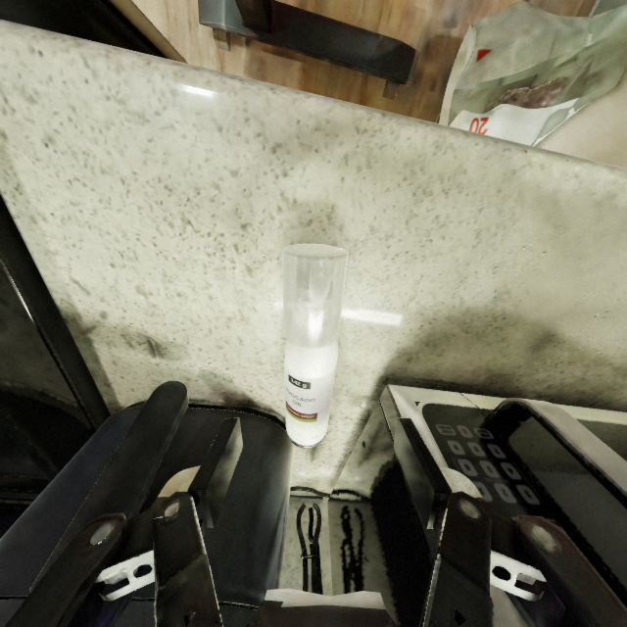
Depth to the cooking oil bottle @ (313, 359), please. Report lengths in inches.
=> roughly 7 inches
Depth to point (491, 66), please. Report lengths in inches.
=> roughly 21 inches
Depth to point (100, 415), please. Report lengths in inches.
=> roughly 11 inches
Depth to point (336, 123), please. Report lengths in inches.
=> roughly 6 inches
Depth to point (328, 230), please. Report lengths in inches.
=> roughly 7 inches
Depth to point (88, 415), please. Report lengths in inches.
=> roughly 10 inches
